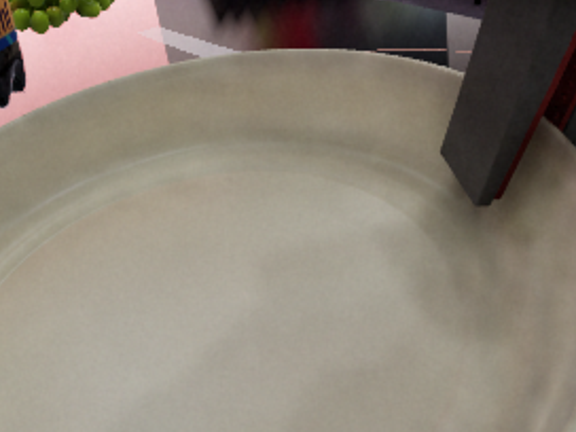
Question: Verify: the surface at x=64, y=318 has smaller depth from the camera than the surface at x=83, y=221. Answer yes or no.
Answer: yes

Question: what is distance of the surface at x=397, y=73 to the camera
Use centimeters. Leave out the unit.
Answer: 17.3

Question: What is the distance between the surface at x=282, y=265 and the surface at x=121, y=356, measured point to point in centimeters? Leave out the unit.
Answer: 4.8

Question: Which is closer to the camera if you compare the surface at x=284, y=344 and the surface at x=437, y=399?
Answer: surface at x=437, y=399

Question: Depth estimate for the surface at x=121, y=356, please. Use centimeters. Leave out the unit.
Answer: 13.6

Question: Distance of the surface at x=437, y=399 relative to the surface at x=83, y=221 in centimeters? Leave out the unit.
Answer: 13.1

